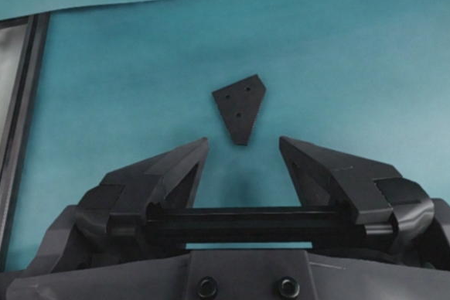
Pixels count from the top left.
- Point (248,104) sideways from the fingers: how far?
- Roughly 0.5 cm right.
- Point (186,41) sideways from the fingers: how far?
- Roughly 6.1 cm left.
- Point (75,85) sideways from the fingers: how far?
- Roughly 17.6 cm left.
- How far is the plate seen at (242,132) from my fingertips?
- The fingertips are 3.6 cm from the plate.
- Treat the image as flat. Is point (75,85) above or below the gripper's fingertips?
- In the image, point (75,85) is above the gripper's fingertips.
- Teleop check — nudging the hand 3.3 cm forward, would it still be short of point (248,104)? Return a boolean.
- True
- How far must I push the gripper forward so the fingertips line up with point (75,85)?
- 9.7 cm.
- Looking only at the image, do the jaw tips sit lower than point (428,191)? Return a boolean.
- False.
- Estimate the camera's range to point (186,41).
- The depth is 24.5 cm.
